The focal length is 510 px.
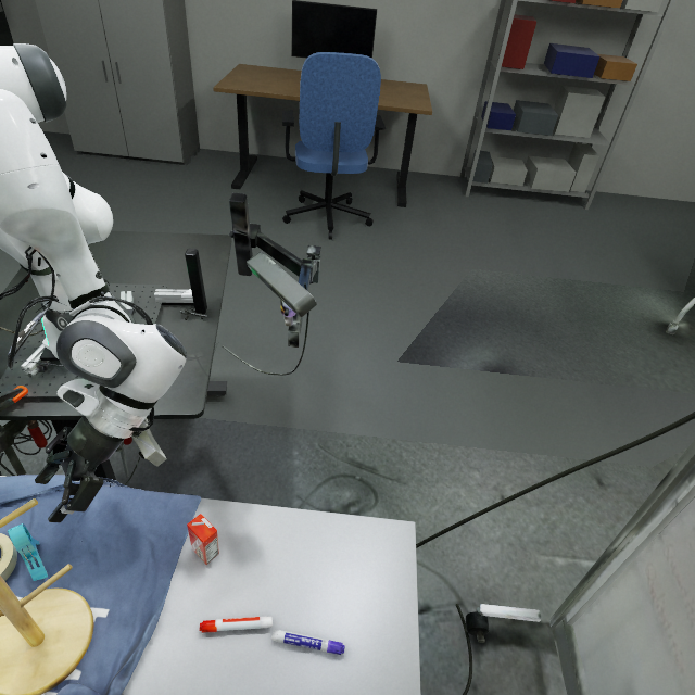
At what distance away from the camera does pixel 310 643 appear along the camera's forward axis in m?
0.84

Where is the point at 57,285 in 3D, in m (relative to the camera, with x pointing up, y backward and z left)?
(0.132, -1.070, 0.615)

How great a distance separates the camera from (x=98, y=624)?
2.791ft

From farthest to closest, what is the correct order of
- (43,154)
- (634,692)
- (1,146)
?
(634,692) → (43,154) → (1,146)

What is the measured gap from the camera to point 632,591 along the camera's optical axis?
1.20 m

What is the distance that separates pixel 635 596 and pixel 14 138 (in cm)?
149.6

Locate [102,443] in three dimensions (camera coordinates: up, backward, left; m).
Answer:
(-0.153, -0.803, 0.389)

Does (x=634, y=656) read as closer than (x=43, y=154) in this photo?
No

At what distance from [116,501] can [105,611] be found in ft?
0.72

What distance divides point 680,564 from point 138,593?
3.515 feet

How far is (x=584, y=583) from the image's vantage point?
1351 millimetres

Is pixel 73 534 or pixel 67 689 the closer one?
pixel 67 689

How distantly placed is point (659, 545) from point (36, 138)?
1394mm

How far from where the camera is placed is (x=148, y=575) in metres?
0.92

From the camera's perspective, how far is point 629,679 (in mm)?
1175

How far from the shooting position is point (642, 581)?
3.826 feet

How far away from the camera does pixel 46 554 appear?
935 mm

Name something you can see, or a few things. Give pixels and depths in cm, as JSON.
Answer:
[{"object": "red marker", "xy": [256, 620], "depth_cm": 86.3}, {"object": "purple marker", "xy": [317, 644], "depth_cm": 84.3}, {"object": "small red carton", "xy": [199, 538], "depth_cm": 89.5}, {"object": "teal clip", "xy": [20, 531], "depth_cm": 84.9}]
